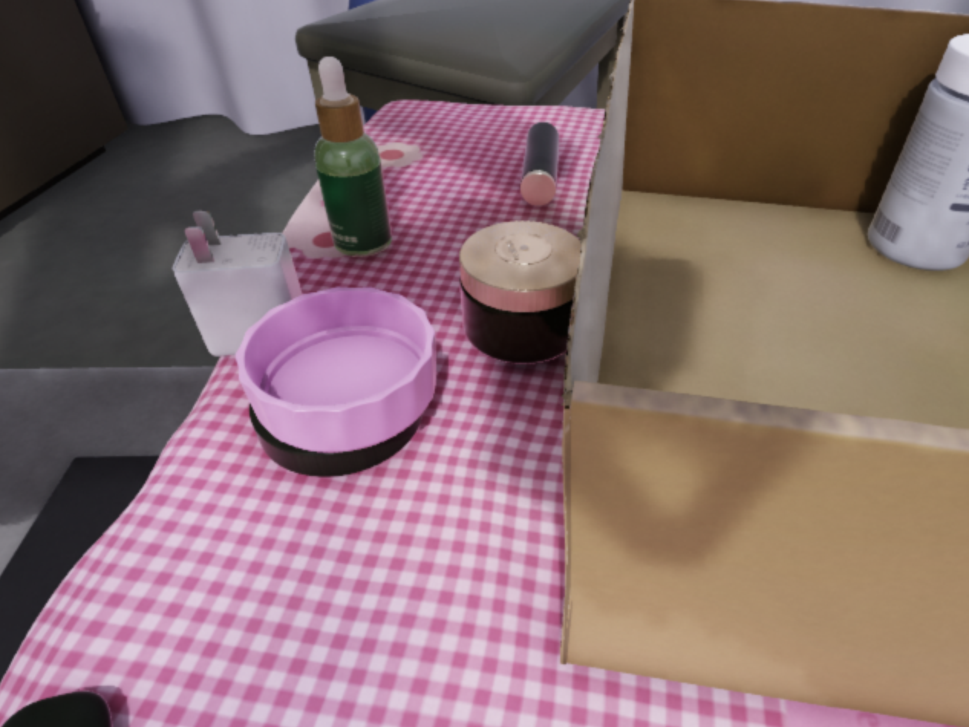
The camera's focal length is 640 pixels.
Operator: I'm about to grab the purple round dish seen at 291,358. How wide is it?
Robot: 65 mm
Operator: teleop here, will the green dropper bottle seen at 349,184 fit between the pads at 65 mm open?
Robot: yes
Operator: What is the longest measurement of the green dropper bottle seen at 349,184?
Robot: 58 mm
Operator: i need the depth for the white supplement bottle seen at 936,216
Robot: 312 mm
